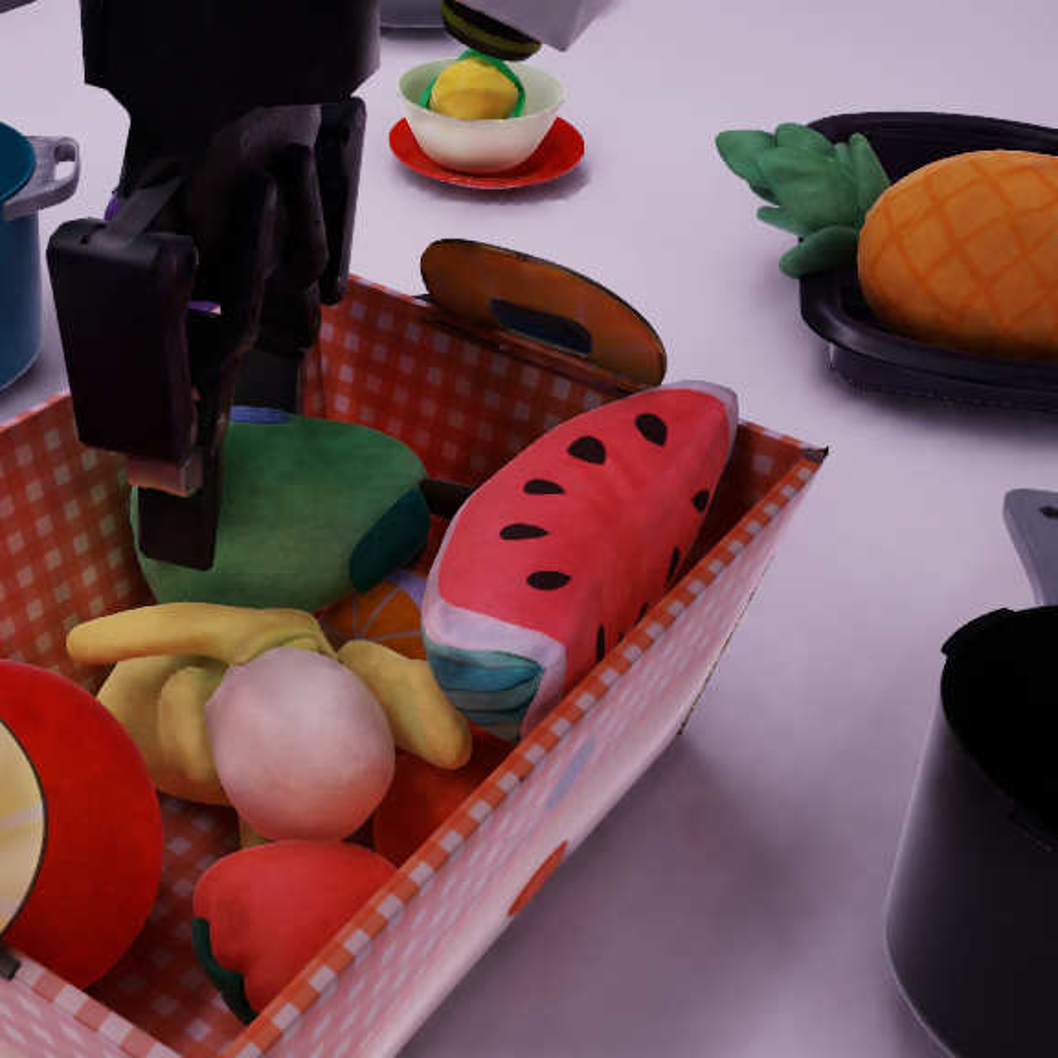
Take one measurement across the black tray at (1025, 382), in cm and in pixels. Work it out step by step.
Real size ≈ 10.1 cm
Opposite edges: (799, 303), (1038, 411)
Apparent size = √((1038 - 799)² + (411 - 303)²) = 262 px
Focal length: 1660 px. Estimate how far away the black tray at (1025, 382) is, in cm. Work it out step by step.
Distance = focal length × real size / apparent size = 1660 × 10.1 / 262 = 64.0 cm
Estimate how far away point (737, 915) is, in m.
0.441
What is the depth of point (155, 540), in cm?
43.8
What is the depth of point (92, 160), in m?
0.821
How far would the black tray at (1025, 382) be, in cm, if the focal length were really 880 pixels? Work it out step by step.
Distance = focal length × real size / apparent size = 880 × 10.1 / 262 = 33.9 cm
